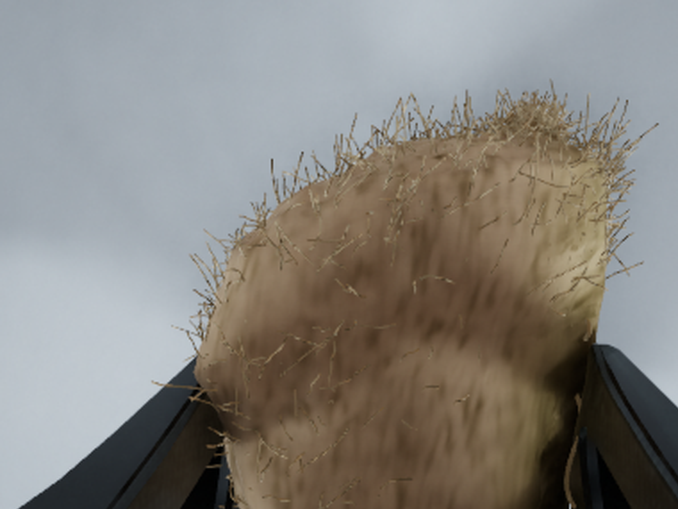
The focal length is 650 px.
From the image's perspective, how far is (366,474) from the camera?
83 mm

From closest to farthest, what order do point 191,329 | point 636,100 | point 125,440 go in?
point 125,440 → point 636,100 → point 191,329

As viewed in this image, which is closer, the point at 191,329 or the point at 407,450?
the point at 407,450

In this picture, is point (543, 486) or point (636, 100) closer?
point (543, 486)

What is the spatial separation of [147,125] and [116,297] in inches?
1.63

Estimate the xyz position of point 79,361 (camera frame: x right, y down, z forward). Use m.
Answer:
(-0.064, 0.027, 0.167)

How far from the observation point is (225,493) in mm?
96

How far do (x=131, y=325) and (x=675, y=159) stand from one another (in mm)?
131

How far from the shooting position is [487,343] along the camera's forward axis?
86 mm

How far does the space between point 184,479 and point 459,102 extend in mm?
96

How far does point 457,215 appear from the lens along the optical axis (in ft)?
0.261

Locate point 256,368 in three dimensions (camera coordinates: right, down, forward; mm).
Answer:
(-10, 14, 78)

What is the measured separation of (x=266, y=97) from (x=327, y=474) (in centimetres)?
8.8

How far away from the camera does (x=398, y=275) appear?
0.255 ft

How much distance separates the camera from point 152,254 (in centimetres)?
15.7

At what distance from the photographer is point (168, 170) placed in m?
0.151

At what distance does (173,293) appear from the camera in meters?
0.159

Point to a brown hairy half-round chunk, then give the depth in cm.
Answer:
(364, 284), 7.7 cm
